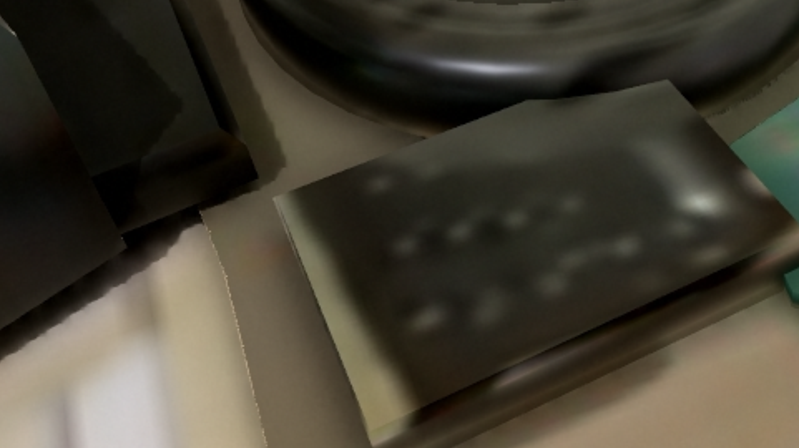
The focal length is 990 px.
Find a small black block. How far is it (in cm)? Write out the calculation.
Position in the image: (517, 206)
Endpoints: (329, 338), (749, 169)
Span in pixels = √((749 − 329)² + (338 − 169)²) = 453 px
True span ≈ 6.3 cm
Distance = focal length × true span / span in pixels = 990 × 6.3 / 453 = 13.8 cm
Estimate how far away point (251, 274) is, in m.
0.15
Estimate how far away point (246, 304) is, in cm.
14.9
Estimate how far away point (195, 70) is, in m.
0.16
